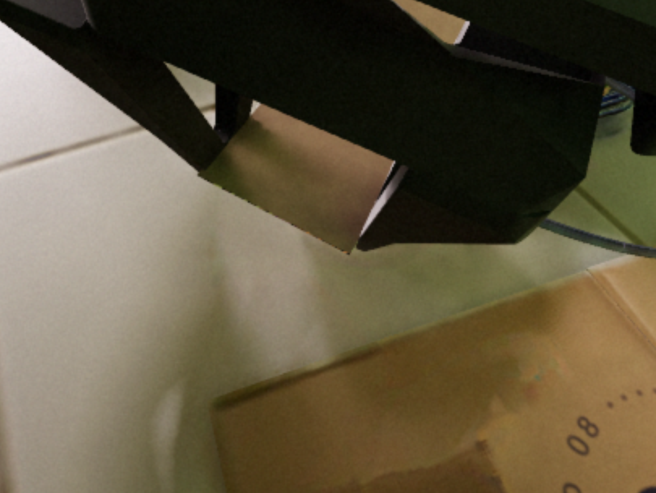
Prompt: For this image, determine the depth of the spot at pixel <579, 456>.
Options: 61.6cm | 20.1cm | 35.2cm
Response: 20.1cm

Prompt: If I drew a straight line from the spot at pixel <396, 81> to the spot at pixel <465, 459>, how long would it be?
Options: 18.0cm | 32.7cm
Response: 18.0cm

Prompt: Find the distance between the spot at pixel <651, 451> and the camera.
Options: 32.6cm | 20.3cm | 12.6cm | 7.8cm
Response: 20.3cm

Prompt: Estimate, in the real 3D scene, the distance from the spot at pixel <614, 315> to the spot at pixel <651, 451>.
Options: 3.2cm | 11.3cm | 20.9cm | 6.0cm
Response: 6.0cm

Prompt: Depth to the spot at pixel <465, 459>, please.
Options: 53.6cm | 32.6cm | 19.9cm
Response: 19.9cm

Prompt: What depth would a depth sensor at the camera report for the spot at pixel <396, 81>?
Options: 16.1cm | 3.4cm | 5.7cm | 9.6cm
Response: 5.7cm

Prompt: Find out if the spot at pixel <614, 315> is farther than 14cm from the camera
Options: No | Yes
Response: Yes

